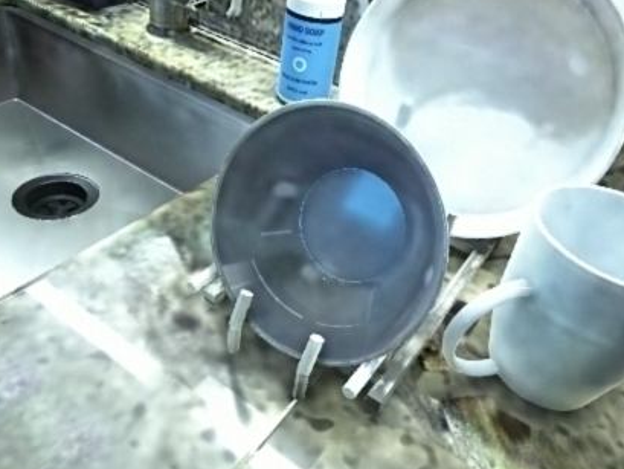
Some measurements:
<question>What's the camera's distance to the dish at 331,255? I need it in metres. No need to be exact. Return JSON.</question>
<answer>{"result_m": 0.35}</answer>
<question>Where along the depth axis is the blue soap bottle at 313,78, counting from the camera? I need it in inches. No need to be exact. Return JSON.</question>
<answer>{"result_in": 23}</answer>
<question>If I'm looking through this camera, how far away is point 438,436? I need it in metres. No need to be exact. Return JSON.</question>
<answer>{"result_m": 0.32}</answer>
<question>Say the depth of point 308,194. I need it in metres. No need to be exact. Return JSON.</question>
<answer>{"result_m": 0.36}</answer>
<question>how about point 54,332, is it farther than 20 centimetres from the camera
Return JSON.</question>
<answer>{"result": true}</answer>
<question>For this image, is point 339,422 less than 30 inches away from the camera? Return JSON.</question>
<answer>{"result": true}</answer>
